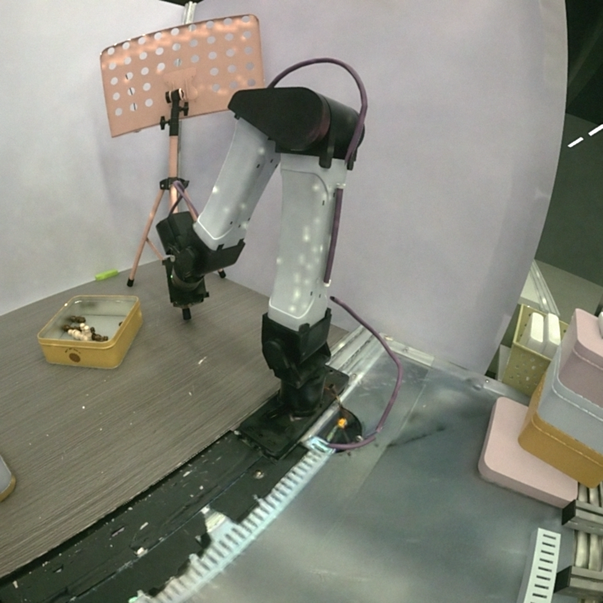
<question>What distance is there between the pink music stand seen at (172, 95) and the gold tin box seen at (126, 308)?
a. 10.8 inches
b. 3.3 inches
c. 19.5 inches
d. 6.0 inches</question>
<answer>c. 19.5 inches</answer>
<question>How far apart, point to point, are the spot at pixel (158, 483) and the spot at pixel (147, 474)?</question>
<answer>0.8 inches</answer>
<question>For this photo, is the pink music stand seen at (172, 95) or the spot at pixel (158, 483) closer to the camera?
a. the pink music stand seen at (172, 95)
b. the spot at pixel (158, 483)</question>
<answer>b. the spot at pixel (158, 483)</answer>
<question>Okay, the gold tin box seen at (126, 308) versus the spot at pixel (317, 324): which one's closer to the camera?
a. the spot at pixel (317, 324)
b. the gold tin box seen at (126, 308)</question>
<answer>a. the spot at pixel (317, 324)</answer>
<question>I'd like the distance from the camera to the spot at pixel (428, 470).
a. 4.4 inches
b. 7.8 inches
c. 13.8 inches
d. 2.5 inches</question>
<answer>c. 13.8 inches</answer>
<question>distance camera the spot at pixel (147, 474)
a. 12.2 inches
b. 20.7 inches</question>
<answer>a. 12.2 inches</answer>
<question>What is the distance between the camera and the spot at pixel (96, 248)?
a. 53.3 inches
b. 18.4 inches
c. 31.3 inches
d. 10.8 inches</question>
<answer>c. 31.3 inches</answer>
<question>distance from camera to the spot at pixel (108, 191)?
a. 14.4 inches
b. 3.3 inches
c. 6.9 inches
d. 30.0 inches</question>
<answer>d. 30.0 inches</answer>
